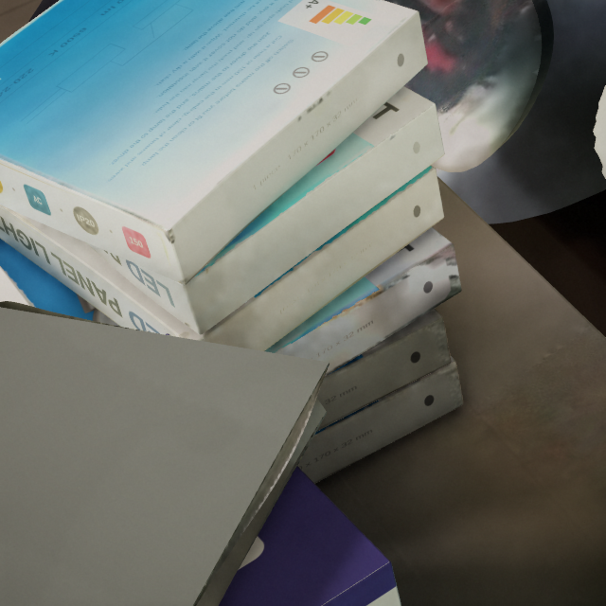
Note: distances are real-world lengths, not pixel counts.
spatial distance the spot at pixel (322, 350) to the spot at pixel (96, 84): 15.7 cm
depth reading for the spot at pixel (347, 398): 91.6 cm
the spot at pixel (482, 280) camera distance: 102.3 cm
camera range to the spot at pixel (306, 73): 85.9 cm
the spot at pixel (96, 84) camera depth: 88.0 cm
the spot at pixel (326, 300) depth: 88.6 cm
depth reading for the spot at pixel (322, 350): 88.9 cm
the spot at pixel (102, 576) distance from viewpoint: 68.1 cm
